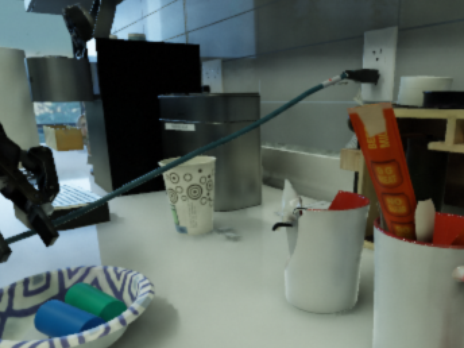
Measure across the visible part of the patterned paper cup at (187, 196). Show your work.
Actual size ~ 6.8 cm
Edges: (168, 196), (213, 196)
Size in the image = 213 - 168 = 45 px
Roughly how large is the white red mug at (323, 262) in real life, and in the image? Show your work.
Actual size ~ 12.4 cm
Edges: (316, 314), (332, 201)
Size in the image = sqrt((332 - 316)**2 + (314 - 201)**2) = 114 px
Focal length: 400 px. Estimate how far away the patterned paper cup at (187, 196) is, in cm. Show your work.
Distance = focal length * actual size / size in the image = 400 * 6.8 / 45 = 60.4 cm
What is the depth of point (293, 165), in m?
0.903
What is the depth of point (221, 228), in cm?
66.4
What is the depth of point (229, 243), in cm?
60.3
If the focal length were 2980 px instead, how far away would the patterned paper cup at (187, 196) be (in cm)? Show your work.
Distance = focal length * actual size / size in the image = 2980 * 6.8 / 45 = 450.3 cm
